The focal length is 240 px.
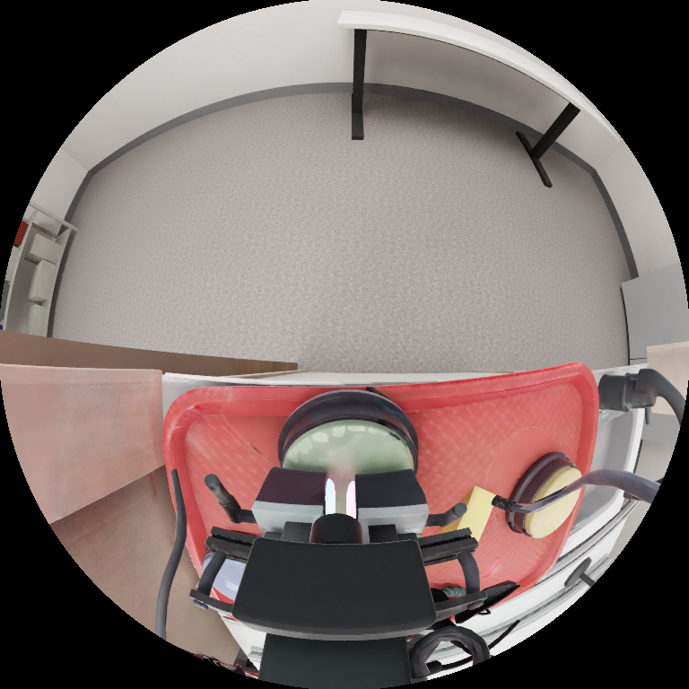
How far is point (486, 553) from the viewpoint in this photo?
0.459 ft

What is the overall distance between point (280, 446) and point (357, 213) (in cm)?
106.0

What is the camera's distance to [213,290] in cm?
93.1

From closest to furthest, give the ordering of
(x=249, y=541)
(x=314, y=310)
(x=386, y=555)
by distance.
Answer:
(x=386, y=555) < (x=249, y=541) < (x=314, y=310)

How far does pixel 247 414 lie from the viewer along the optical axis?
0.501 ft

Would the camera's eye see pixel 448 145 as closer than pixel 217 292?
No

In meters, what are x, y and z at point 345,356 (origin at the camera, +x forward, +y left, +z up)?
(0.904, -0.005, -0.046)

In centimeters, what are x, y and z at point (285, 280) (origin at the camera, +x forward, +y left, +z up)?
(93.2, 24.0, 26.2)

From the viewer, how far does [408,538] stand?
6.2cm

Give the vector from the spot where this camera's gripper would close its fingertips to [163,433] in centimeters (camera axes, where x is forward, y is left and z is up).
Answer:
(3.1, 13.7, -0.2)

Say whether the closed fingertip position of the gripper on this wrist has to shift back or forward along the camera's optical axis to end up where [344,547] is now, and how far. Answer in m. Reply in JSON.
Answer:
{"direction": "back", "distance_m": 0.076}

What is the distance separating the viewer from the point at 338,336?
911mm

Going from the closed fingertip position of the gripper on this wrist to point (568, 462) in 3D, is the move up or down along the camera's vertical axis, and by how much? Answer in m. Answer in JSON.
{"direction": "down", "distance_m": 0.036}

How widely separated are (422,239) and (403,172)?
1.396 ft

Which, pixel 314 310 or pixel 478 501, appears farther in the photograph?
pixel 314 310

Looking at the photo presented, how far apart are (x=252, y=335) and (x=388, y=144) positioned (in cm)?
127.0

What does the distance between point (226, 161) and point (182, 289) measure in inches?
33.18

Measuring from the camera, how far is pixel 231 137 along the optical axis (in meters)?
1.032

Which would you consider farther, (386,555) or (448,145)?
(448,145)

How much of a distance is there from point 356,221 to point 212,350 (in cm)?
84.0

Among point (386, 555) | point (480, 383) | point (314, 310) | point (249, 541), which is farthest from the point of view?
point (314, 310)

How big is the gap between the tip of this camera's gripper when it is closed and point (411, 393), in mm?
66

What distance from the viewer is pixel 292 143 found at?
101.1cm

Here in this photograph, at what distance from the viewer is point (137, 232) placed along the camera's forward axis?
0.973 meters

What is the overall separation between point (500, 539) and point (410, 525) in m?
0.192

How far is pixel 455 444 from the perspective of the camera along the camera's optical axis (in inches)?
5.98

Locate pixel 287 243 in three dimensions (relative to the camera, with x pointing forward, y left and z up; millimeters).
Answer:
(947, 246, 436)
